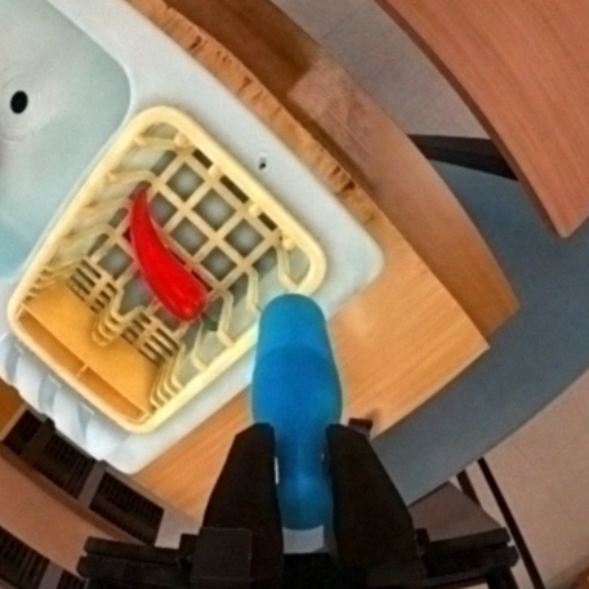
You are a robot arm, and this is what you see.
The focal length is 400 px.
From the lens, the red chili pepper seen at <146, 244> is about 0.24 m away.
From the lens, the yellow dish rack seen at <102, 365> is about 0.24 m away.
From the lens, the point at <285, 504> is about 0.09 m away.
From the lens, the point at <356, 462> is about 0.09 m away.
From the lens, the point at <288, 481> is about 0.09 m away.
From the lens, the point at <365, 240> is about 0.22 m away.
